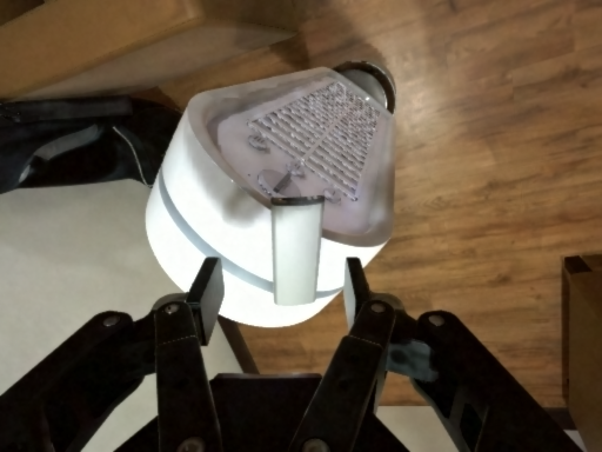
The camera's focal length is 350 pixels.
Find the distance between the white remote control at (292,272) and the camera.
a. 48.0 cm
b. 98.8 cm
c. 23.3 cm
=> c.
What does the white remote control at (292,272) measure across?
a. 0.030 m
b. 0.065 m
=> a.
